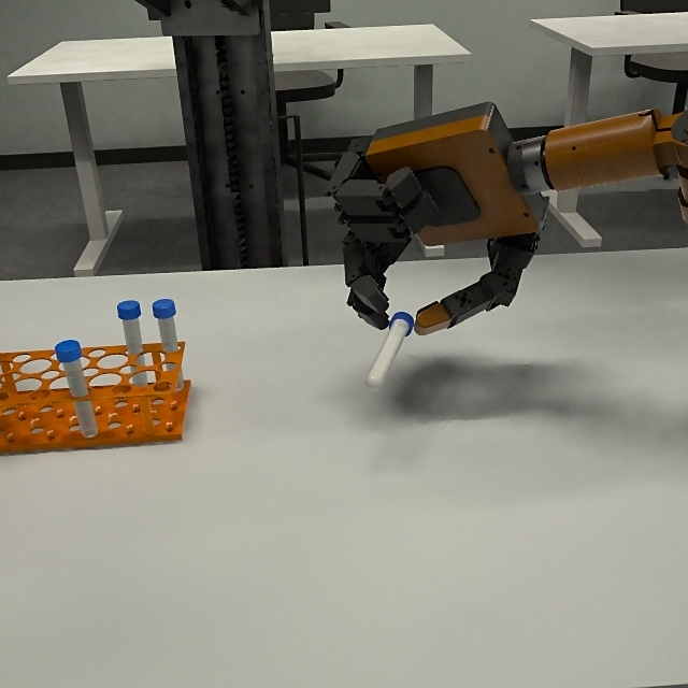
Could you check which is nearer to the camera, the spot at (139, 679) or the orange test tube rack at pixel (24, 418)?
Weighing the spot at (139, 679) against the orange test tube rack at pixel (24, 418) for camera distance, the nearer is the spot at (139, 679).
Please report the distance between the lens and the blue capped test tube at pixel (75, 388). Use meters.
The photo places the blue capped test tube at pixel (75, 388) at a depth of 0.72 metres.
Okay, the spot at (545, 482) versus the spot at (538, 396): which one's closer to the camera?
From the camera's viewpoint, the closer of the spot at (545, 482) and the spot at (538, 396) is the spot at (545, 482).
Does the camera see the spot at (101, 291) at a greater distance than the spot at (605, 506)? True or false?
True.
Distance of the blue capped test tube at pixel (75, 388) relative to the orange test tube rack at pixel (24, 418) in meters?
The orange test tube rack at pixel (24, 418) and the blue capped test tube at pixel (75, 388) are 0.11 metres apart.
